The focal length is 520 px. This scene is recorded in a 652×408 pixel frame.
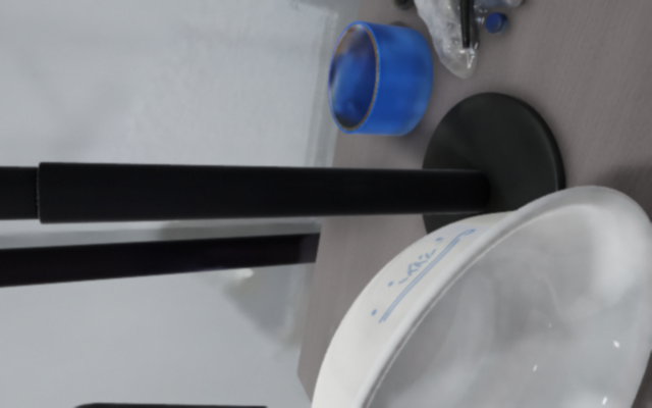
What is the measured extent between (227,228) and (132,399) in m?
0.278

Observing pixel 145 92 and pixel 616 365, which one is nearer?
pixel 616 365

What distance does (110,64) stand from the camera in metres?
0.525

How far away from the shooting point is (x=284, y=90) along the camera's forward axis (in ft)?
2.004

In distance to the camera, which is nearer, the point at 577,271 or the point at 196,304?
the point at 577,271

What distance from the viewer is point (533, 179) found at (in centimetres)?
27.2

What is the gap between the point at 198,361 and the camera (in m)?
0.726

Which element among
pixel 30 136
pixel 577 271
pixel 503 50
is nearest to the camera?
pixel 577 271

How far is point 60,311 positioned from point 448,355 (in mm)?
552

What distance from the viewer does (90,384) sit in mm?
671

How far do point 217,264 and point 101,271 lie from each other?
12.2 cm

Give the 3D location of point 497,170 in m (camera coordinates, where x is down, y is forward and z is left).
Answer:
(-0.019, 0.296, -0.098)

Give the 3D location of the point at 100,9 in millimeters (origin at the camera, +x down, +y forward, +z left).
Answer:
(-188, 502, 219)

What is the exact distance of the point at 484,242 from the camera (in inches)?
4.76

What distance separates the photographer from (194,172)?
0.760ft

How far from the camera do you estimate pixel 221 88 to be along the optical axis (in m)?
0.580

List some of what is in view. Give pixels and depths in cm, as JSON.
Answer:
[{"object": "blue cap", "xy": [500, 20], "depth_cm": 29.2}]

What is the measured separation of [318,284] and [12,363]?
0.388m
